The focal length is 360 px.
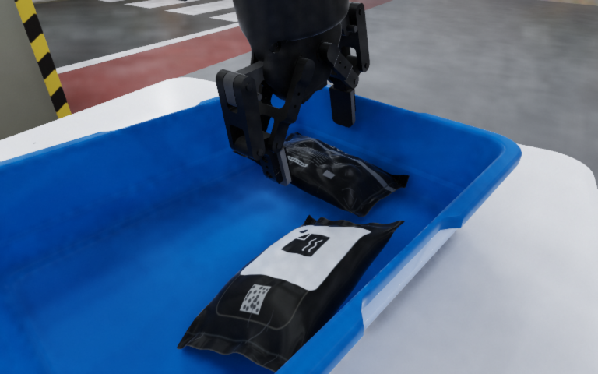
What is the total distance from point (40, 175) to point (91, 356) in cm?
12.6

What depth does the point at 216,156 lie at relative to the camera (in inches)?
13.46

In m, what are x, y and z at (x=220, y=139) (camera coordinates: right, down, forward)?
(-0.073, -0.045, 0.341)

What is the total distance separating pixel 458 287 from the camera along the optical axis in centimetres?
24.5

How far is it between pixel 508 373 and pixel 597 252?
0.146 metres

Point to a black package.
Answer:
(314,167)

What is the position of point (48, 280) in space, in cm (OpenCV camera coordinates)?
(-16.7, 6.2, 24.2)

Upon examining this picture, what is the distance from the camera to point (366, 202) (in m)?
0.292

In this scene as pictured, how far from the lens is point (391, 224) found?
248mm

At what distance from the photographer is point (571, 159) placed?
393mm

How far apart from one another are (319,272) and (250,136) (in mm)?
99

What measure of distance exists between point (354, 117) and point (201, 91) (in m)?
0.321

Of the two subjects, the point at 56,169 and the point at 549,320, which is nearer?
the point at 549,320

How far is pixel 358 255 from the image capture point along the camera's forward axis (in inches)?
8.48

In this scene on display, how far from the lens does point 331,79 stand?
0.319 meters

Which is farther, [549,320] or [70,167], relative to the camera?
[70,167]

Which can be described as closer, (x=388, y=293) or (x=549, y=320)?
(x=388, y=293)

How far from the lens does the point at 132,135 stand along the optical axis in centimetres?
28.2
